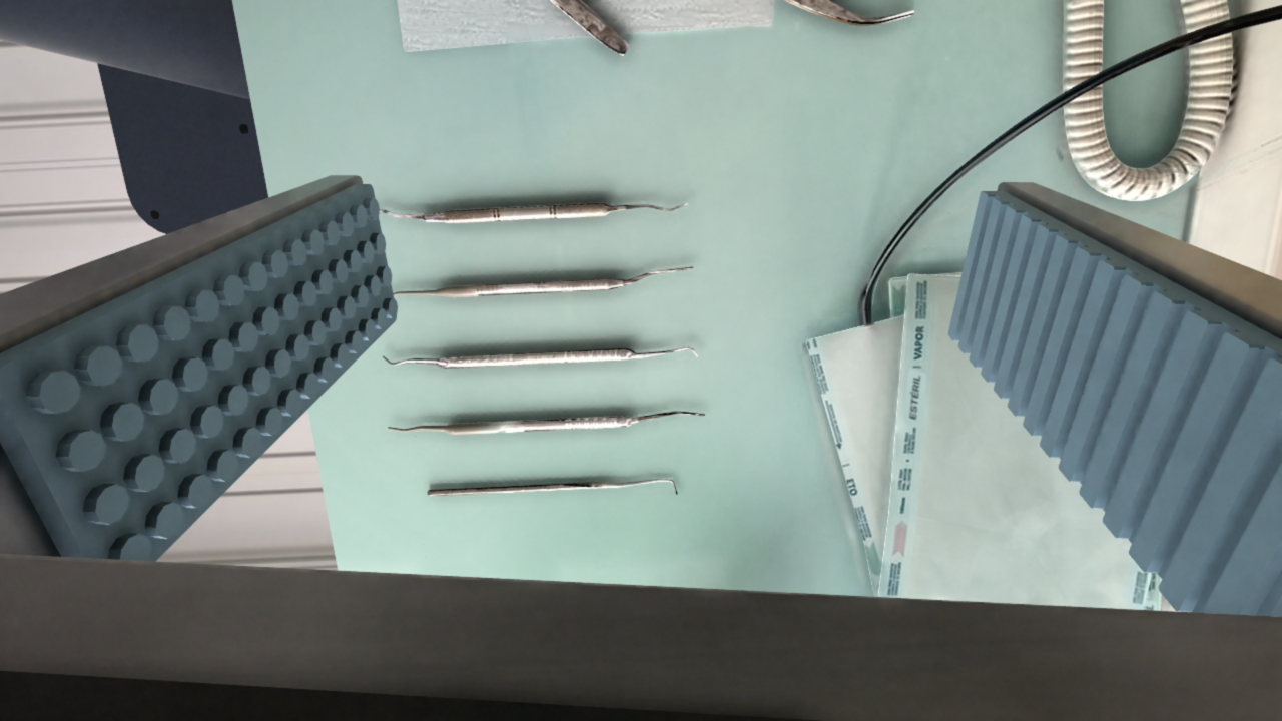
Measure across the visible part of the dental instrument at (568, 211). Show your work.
Actual span ≈ 15.2 cm
Edge pixels: (395, 217), (679, 208)
Apparent span = √((679 - 395)² + (217 - 208)²) = 284 px
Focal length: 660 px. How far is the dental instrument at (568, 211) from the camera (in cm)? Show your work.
Depth = focal length · actual span / apparent span = 660 · 15.2 / 284 = 35.3 cm
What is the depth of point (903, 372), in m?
0.359
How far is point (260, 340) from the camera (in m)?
0.073
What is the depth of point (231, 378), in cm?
6.8
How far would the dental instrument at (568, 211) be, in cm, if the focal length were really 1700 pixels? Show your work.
Depth = focal length · actual span / apparent span = 1700 · 15.2 / 284 = 91.0 cm
